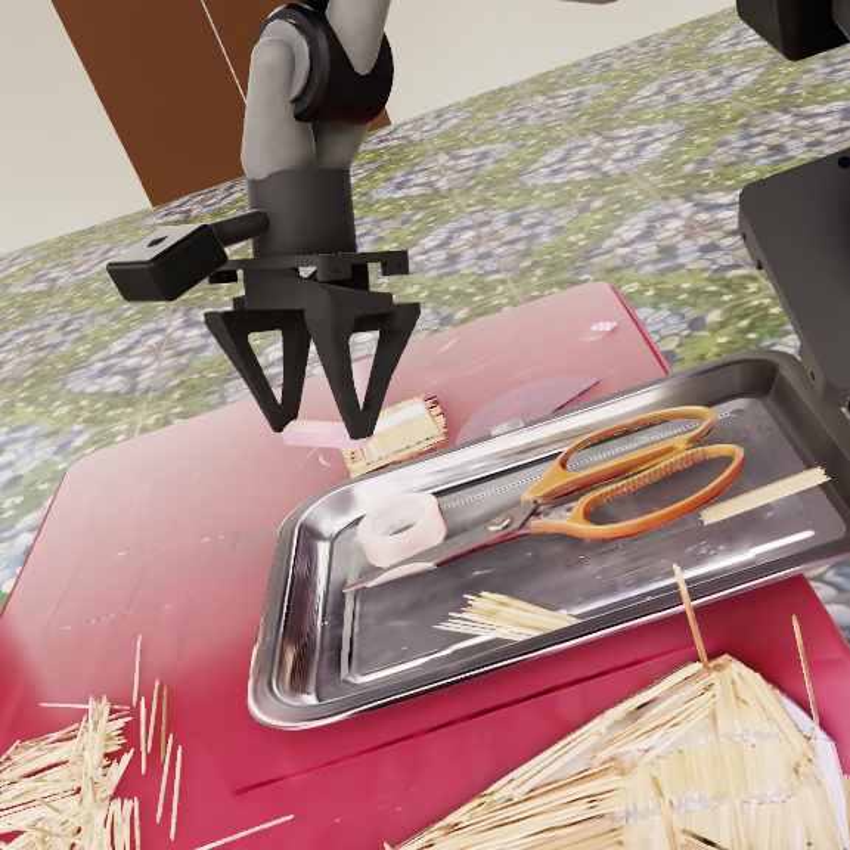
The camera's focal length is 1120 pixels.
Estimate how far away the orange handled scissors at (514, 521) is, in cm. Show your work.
Physical size ~ 21.1 cm
Edge pixels: (345, 585), (721, 444)
Apparent size = sqrt((721 - 345)**2 + (585 - 444)**2) = 402 px
Distance = focal length * physical size / apparent size = 1120 * 21.1 / 402 = 58.8 cm
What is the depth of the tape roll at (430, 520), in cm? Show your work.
Physical size ~ 4.7 cm
Edge pixels: (361, 545), (441, 509)
Apparent size = sqrt((441 - 361)**2 + (545 - 509)**2) = 88 px
Distance = focal length * physical size / apparent size = 1120 * 4.7 / 88 = 59.8 cm
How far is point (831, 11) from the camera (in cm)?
30.8
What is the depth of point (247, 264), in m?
0.60
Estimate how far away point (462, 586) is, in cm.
57.0
